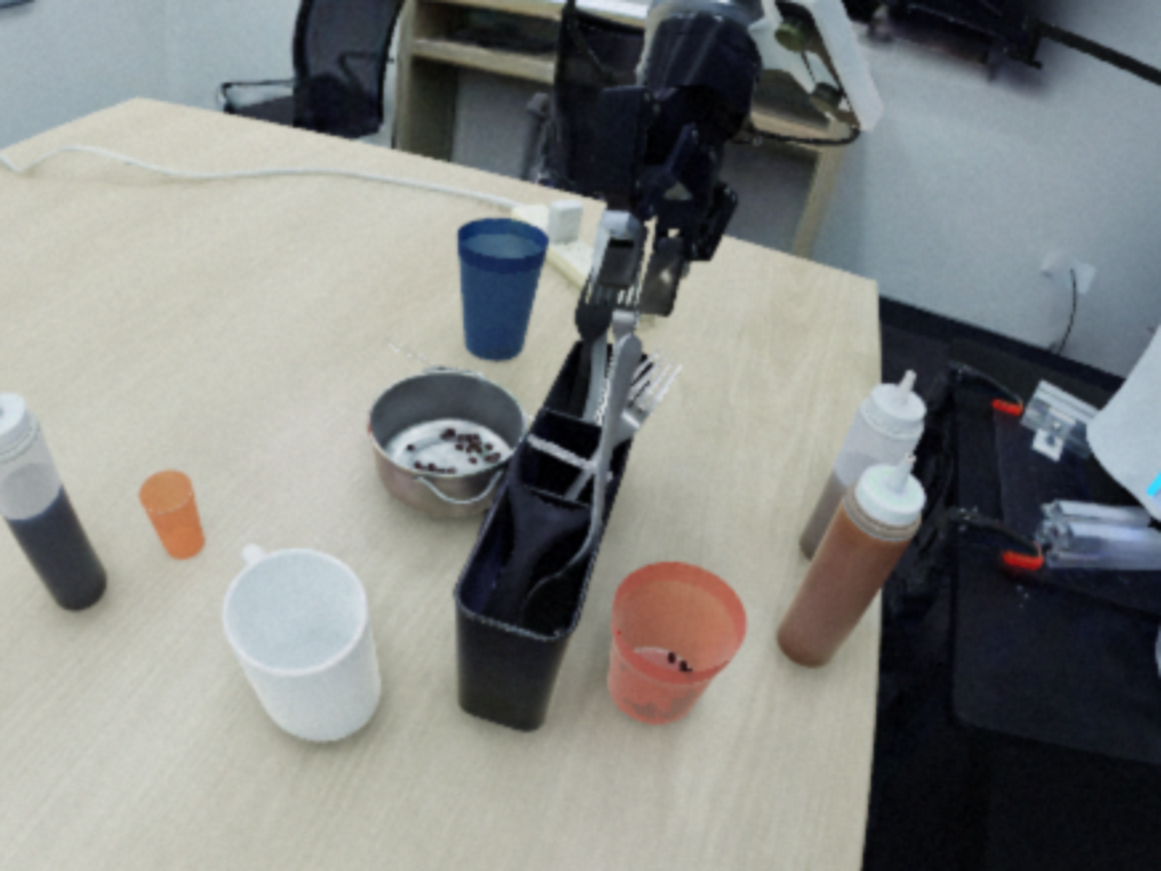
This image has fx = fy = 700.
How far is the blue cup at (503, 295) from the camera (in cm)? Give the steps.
True size ≈ 13.6 cm
Opposite edges: (503, 218), (503, 359)
Size in the image = 359 - 218 = 141 px
Distance from the camera = focal length * true size / size in the image = 700 * 13.6 / 141 = 67.5 cm
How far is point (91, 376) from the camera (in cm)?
50.5
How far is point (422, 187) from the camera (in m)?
0.969
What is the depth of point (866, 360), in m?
0.795
